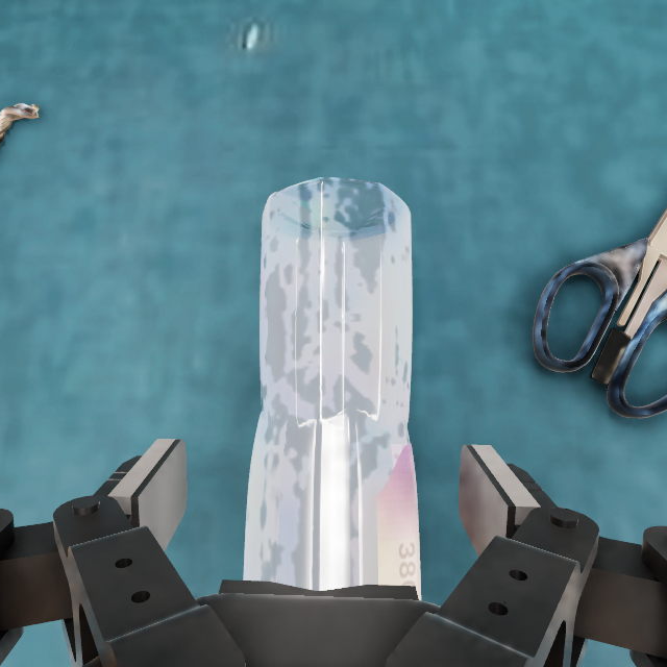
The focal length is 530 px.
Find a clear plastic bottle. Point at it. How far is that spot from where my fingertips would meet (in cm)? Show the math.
Where the fingertips would meet: at (321, 470), depth ≈ 15.1 cm
Clear plastic bottle: at (352, 466), depth ≈ 15.0 cm
Ahead = object depth − fingertip depth = 15.0 − 15.1 = -0.1 cm
Right of the fingertips ≈ 0.9 cm
Down from the fingertips ≈ -0.1 cm
Straight-line distance = √(ahead² + right² + down²) = √((-0.1)² + 0.9² + (-0.1)²) = 0.9 cm
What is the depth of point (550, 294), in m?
0.203
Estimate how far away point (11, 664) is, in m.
0.194
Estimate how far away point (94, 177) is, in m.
0.234
